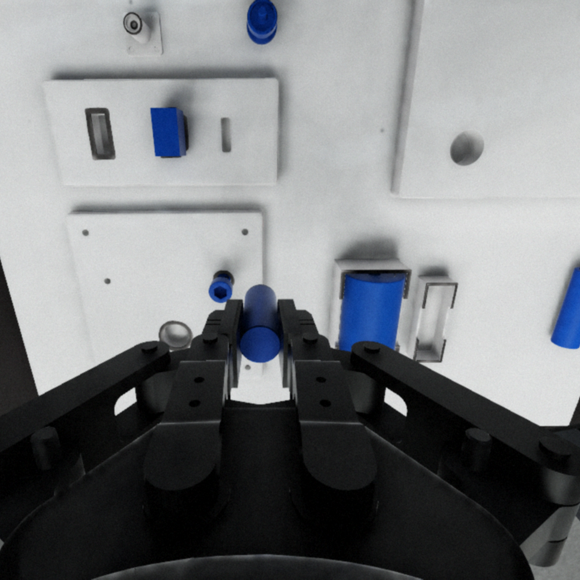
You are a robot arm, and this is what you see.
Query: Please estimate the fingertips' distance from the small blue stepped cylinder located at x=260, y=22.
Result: 13.7 centimeters.
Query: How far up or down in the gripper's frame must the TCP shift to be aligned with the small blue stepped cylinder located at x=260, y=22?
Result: Up: 12.7 centimeters.
